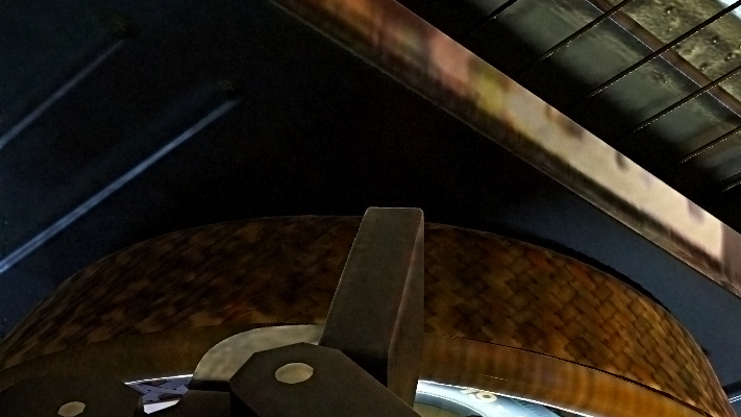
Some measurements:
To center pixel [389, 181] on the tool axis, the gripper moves 65 millimetres to the left and 47 millimetres down.
